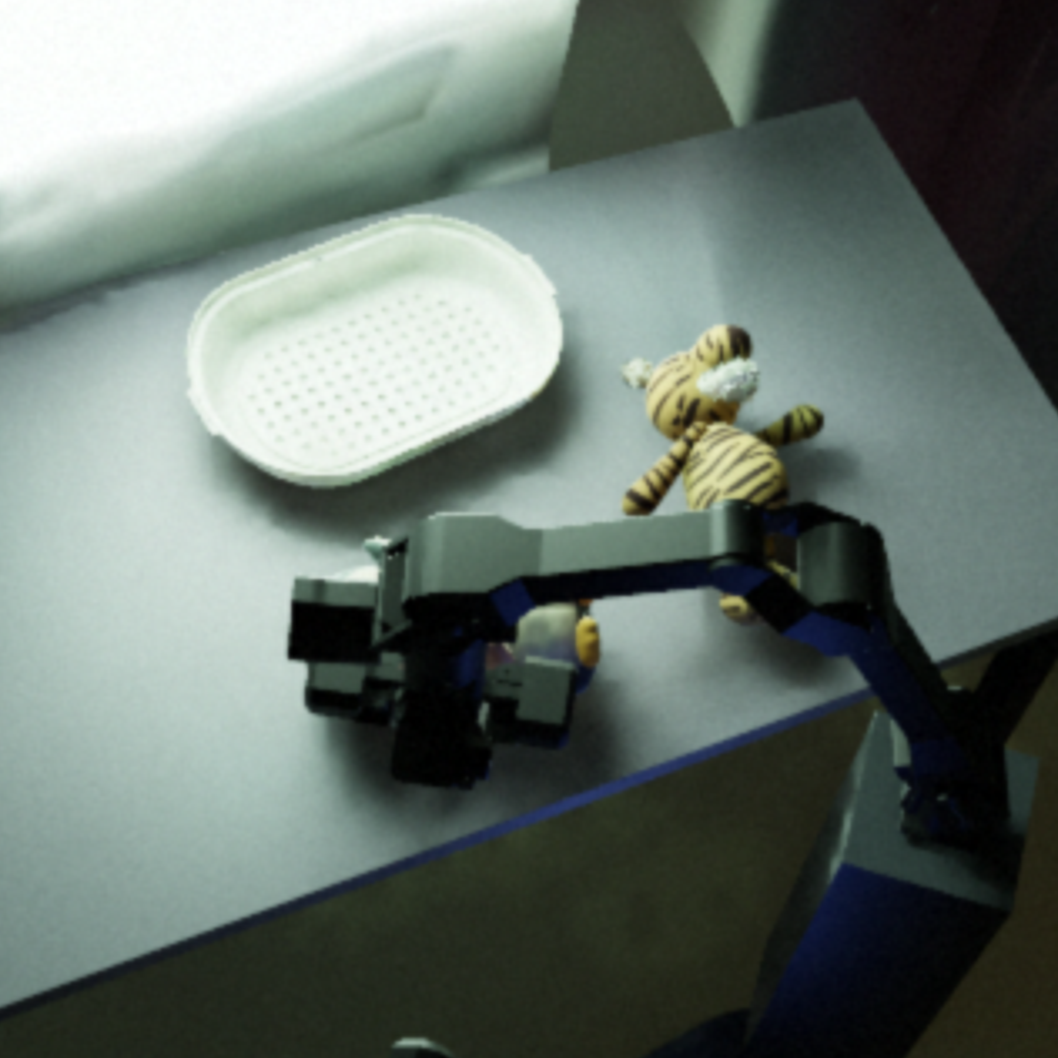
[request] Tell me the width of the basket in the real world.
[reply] 0.32 metres
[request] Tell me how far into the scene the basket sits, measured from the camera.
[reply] 1.70 metres
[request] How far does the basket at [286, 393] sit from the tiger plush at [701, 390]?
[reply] 0.35 metres
